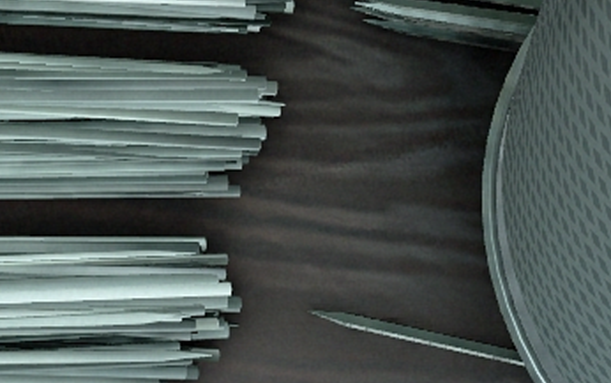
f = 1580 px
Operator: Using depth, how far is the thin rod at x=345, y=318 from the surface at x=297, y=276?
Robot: 0.017 m.
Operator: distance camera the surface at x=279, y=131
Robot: 0.402 m.
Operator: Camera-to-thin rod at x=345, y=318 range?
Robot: 0.385 m.
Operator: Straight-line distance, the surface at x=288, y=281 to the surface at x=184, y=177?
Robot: 0.037 m.
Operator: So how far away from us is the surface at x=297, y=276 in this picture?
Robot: 0.391 m.
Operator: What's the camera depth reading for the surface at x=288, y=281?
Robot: 0.390 m.
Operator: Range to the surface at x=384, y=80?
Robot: 0.406 m.
